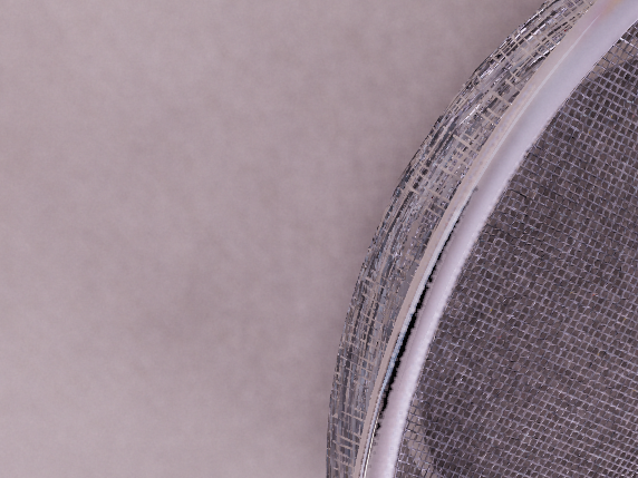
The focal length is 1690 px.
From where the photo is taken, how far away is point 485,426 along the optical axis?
1.115 feet

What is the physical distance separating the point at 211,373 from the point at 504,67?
0.295ft

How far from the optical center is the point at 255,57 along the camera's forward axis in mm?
304

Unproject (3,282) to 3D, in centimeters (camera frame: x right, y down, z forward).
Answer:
(-5.5, 0.8, 29.5)

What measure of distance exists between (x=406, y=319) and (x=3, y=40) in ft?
0.29

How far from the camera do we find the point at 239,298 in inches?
12.50

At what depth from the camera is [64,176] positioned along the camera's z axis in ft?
0.96

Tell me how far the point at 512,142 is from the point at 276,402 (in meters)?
0.11

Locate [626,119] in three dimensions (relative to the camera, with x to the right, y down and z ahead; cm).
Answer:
(5.9, -2.3, 33.3)

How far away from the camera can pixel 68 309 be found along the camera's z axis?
0.30 metres

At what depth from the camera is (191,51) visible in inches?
11.72

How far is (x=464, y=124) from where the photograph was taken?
0.866 ft

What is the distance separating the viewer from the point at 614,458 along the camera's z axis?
37.3 centimetres
